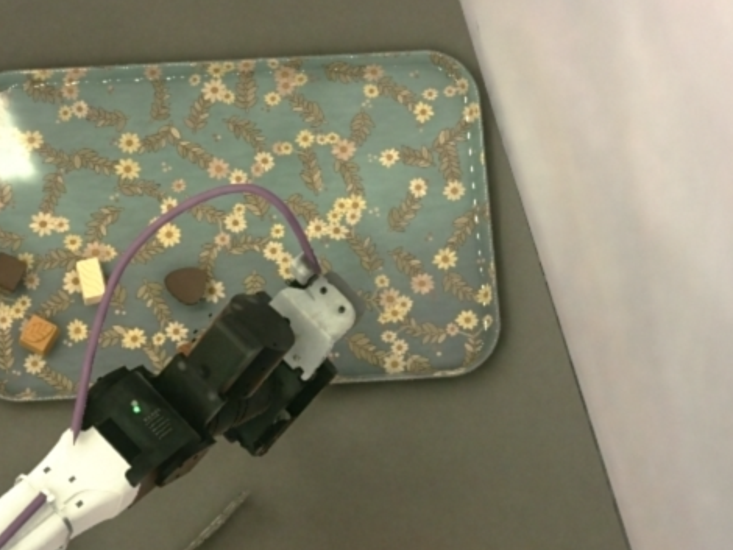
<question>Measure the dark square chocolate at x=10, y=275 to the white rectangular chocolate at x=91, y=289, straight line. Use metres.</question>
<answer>about 0.07m</answer>
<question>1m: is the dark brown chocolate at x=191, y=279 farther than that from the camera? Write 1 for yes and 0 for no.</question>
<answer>1</answer>
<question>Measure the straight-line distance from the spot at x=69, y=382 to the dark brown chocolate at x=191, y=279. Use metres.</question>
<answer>about 0.13m</answer>
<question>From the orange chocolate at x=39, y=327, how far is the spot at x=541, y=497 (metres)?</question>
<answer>about 0.44m</answer>
